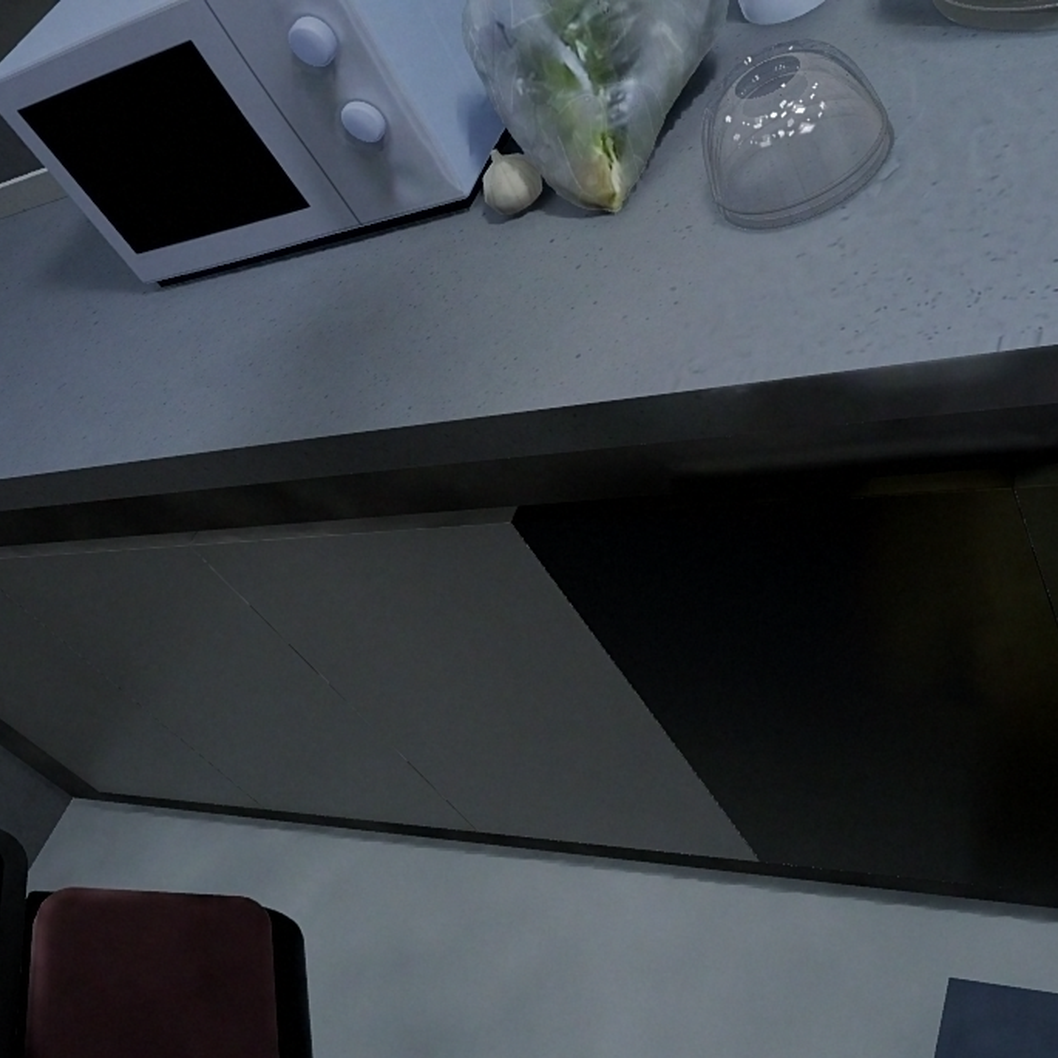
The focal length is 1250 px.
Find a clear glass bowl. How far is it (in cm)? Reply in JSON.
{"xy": [786, 144], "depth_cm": 82.7}
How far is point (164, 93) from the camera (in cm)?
111.2
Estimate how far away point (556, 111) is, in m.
0.973
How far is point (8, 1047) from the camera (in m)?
0.101
